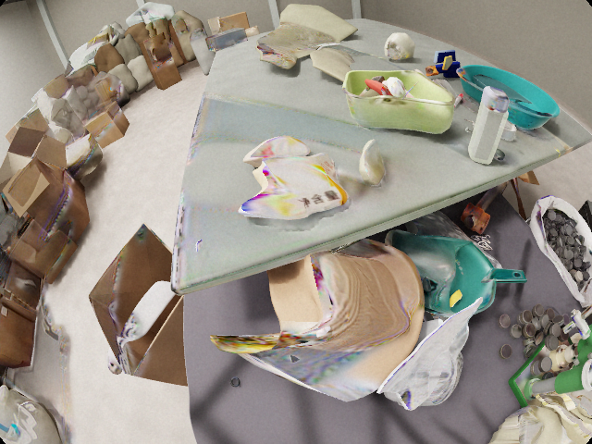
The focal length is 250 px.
<question>For this photo, is the straw hat at <378, 319> or the snack bag at <293, 185> closer to the camera?</question>
<answer>the straw hat</answer>
<question>Please estimate how far the toy gun at <437, 69> lies from the snack bag at <293, 185>. Round it.</question>
<answer>83cm</answer>
<question>What's the distance to the white plastic bag at <449, 337> from the camera position? Round it.</question>
<answer>33cm</answer>
